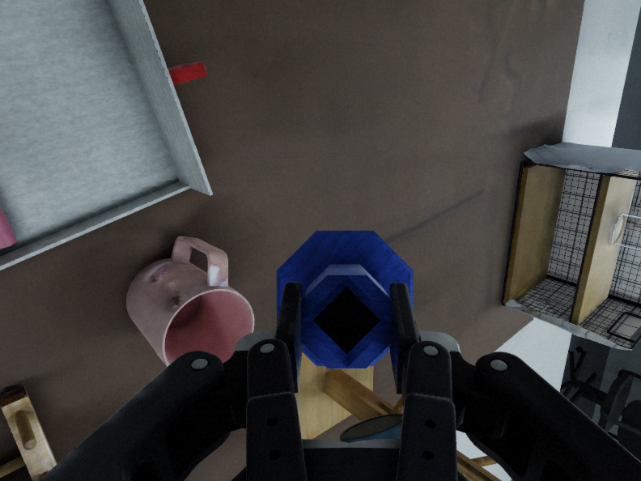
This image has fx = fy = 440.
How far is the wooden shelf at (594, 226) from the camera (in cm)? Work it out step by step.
Real size ≈ 35.0 cm
Edges: (563, 329), (618, 148)
Size in the image = sqrt((618 - 563)^2 + (329 - 148)^2) = 189 px
Distance = focal length * real size / size in the image = 440 * 35.0 / 189 = 81.5 cm
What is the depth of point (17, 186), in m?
0.324
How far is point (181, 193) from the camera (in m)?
0.413
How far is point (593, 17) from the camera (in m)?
0.861
